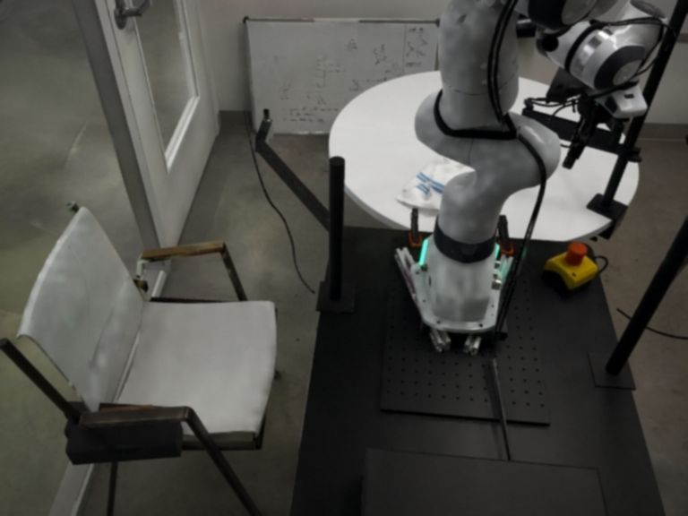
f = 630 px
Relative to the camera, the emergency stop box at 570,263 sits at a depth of 1.3 meters.
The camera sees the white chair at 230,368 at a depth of 1.6 meters.
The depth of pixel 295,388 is 2.1 meters.
